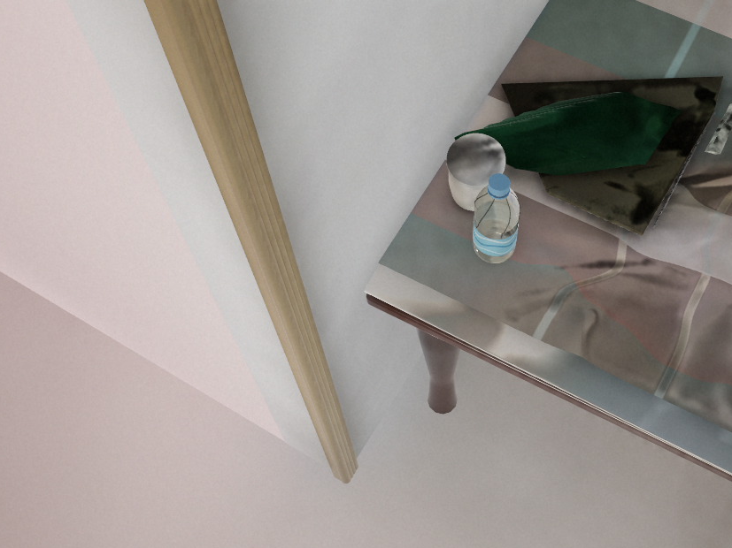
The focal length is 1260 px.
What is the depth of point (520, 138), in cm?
201.6
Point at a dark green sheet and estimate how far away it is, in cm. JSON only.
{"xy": [624, 122], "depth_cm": 203.2}
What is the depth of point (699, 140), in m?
2.044
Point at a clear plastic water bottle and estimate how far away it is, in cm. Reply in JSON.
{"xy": [499, 220], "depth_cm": 186.2}
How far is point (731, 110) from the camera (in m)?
2.020
